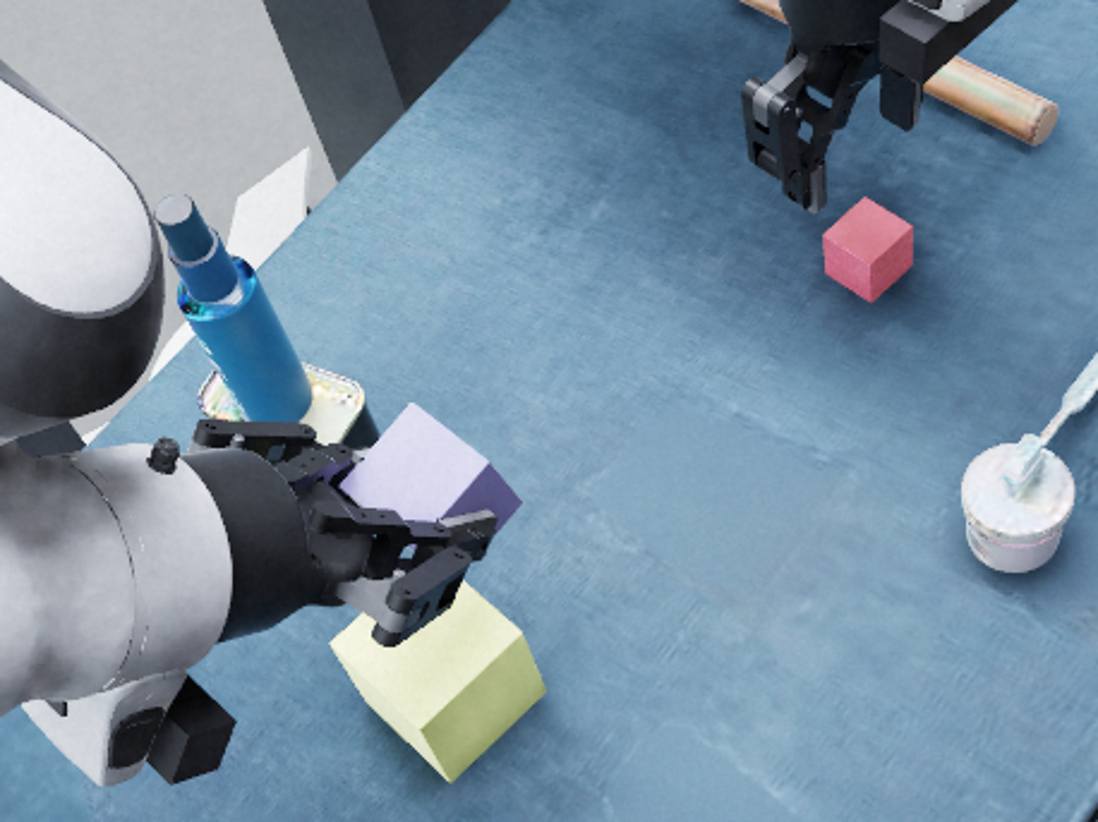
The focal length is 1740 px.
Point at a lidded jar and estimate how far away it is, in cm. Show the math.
Location: (1012, 554)
Edges: (969, 543), (1054, 550)
Size in pixels = √((1054 - 969)² + (550 - 543)²) = 85 px
True size ≈ 4.2 cm
Depth = focal length · true size / size in pixels = 1740 · 4.2 / 85 = 86.0 cm
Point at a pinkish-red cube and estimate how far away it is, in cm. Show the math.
Location: (859, 240)
Edges: (838, 280), (900, 218)
Size in pixels = √((900 - 838)² + (280 - 218)²) = 88 px
True size ≈ 4.9 cm
Depth = focal length · true size / size in pixels = 1740 · 4.9 / 88 = 96.9 cm
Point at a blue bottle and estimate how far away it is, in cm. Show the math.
Location: (214, 300)
Edges: (204, 348), (275, 312)
Size in pixels = √((275 - 204)² + (348 - 312)²) = 80 px
True size ≈ 3.9 cm
Depth = focal length · true size / size in pixels = 1740 · 3.9 / 80 = 84.8 cm
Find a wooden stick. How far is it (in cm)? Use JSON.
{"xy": [979, 85], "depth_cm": 101.9}
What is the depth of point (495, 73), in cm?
114.1
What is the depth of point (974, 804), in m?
0.832
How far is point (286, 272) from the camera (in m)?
1.091
